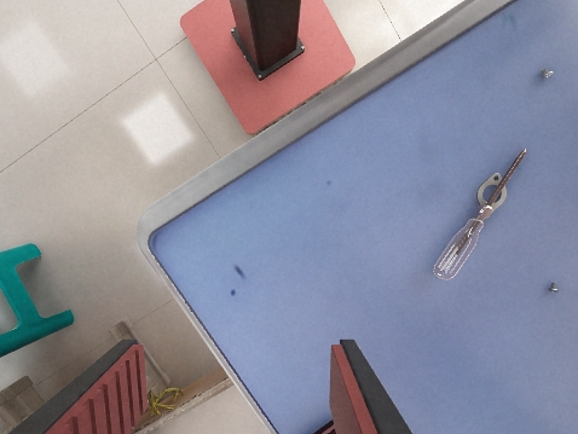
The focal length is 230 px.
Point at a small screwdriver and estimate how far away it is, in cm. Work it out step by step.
Position in the image: (452, 265)
Endpoints: (439, 277), (525, 148)
Size in pixels = √((525 - 439)² + (277 - 148)²) = 155 px
True size ≈ 10.6 cm
Distance from the camera = focal length × true size / size in pixels = 230 × 10.6 / 155 = 15.7 cm
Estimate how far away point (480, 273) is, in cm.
17.4
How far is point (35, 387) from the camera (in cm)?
100.9
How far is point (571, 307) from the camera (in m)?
0.177
